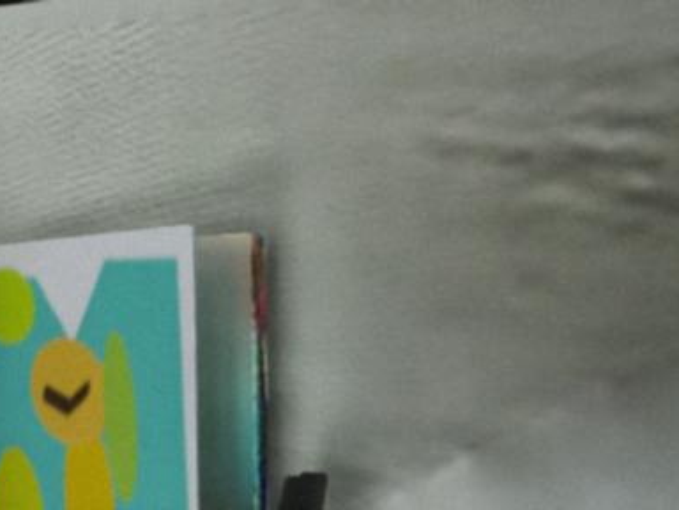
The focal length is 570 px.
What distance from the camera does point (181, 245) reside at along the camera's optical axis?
0.137m

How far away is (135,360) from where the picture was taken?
150mm

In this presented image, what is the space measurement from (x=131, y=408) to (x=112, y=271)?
0.037 m

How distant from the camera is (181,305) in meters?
0.139

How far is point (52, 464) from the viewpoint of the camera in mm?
178

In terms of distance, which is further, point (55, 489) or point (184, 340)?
point (55, 489)

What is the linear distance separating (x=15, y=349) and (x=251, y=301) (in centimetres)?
8.8

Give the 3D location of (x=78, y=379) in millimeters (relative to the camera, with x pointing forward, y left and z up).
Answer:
(167, 76, -36)

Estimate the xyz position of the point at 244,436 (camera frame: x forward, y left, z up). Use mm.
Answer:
(161, 27, -51)

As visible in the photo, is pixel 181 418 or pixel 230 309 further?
pixel 230 309

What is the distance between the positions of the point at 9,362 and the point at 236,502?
0.297 feet

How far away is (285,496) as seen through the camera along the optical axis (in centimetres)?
13.7

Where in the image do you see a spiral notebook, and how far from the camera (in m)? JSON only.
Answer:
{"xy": [62, 381], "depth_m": 0.172}

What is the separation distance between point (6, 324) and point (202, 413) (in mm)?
77

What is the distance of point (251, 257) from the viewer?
0.157 m

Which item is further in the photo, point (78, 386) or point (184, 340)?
point (78, 386)

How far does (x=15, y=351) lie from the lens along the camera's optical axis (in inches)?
7.40

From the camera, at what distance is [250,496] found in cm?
16.2
